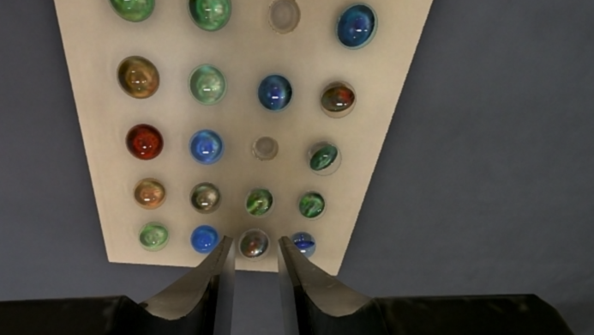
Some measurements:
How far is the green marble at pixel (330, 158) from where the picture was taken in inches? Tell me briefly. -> Estimated at 4.8 in.
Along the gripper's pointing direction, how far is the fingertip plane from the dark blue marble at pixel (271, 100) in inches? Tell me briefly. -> That'd be 0.6 in.
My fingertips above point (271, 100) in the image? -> No.
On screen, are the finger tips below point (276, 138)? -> Yes.
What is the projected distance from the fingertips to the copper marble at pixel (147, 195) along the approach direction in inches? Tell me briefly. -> The copper marble at pixel (147, 195): 0.2 in.
